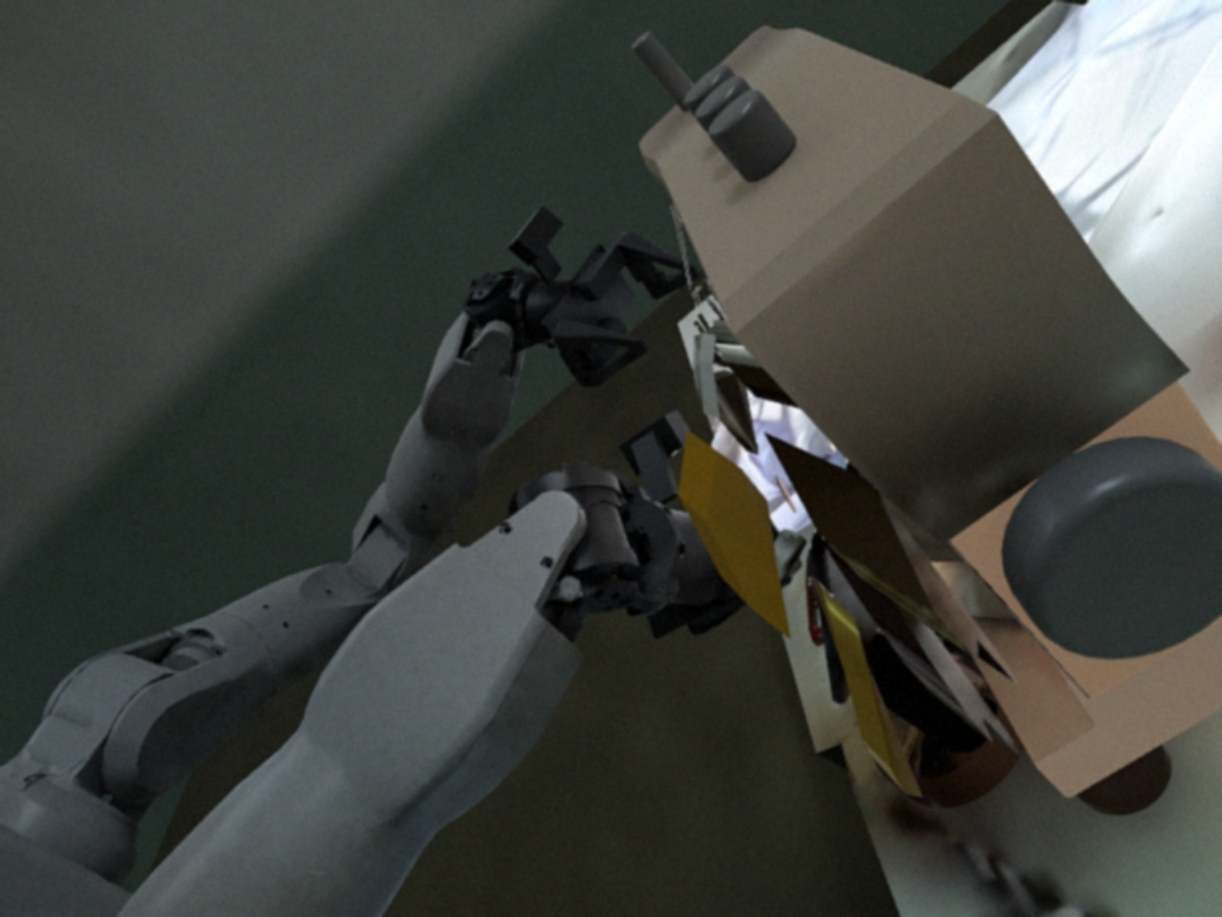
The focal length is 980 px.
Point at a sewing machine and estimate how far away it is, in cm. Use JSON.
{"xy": [1031, 413], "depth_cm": 35.0}
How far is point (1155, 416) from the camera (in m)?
0.35
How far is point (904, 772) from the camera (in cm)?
37.8
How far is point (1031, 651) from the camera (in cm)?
50.0
